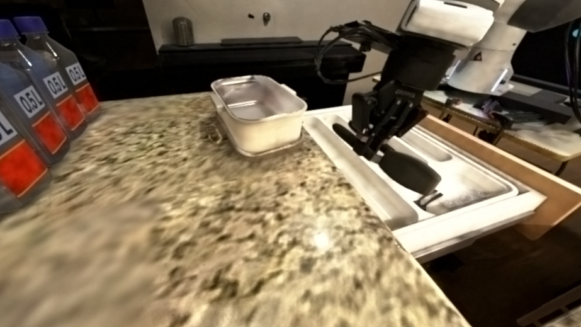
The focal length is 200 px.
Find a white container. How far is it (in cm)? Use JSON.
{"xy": [252, 111], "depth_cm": 41.4}
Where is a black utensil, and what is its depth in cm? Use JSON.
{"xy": [425, 183], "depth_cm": 26.0}
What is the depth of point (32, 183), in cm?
24.0
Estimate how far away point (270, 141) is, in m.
0.30
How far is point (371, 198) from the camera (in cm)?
39.3
